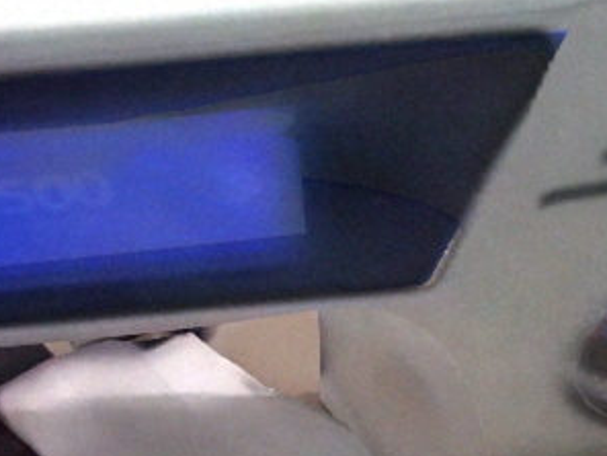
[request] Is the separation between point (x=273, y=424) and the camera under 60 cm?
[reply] Yes.
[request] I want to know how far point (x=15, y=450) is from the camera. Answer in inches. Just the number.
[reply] 13.9
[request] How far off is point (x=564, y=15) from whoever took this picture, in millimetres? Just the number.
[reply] 178
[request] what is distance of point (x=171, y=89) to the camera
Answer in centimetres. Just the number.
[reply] 17.8
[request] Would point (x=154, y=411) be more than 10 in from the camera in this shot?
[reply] Yes.
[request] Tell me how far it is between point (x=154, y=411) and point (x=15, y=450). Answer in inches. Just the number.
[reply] 2.1
